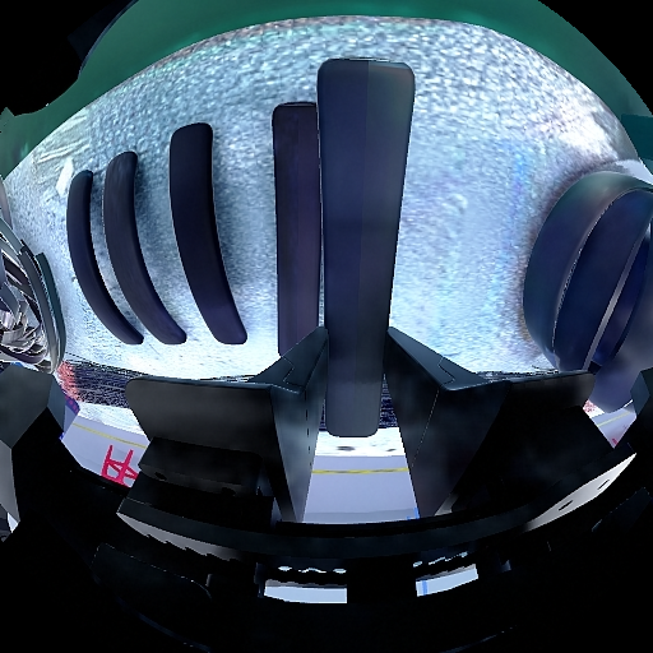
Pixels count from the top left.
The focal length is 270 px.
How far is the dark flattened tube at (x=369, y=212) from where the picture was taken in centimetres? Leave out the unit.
7.6

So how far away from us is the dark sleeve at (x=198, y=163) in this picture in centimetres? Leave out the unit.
10.5

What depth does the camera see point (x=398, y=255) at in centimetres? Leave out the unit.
14.7

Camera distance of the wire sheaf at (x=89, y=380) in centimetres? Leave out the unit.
22.0

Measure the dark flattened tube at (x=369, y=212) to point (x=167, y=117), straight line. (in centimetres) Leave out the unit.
13.3

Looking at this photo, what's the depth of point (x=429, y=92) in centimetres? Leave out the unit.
9.1

